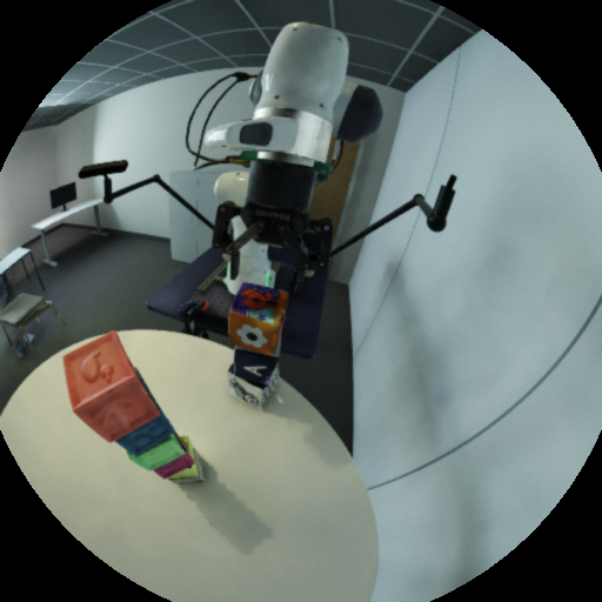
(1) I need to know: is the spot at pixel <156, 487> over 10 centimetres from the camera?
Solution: Yes.
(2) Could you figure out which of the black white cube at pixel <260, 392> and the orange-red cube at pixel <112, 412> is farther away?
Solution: The black white cube.
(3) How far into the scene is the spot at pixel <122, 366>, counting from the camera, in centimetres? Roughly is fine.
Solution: 12 centimetres.
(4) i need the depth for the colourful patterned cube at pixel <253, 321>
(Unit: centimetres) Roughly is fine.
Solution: 31 centimetres.
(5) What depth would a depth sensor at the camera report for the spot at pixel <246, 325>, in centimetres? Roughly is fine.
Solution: 32 centimetres.
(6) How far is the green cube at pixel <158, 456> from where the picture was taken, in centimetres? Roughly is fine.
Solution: 17 centimetres.
